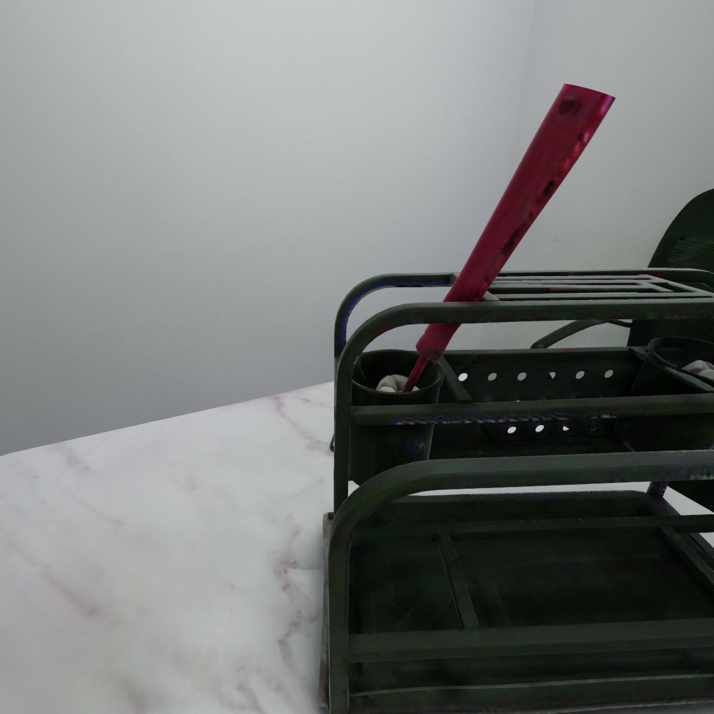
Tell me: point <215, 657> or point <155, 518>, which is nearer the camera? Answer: point <215, 657>
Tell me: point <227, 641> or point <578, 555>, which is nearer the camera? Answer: point <227, 641>
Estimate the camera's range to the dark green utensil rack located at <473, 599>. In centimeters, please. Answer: 32.0cm
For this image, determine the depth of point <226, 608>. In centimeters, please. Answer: 31.8cm
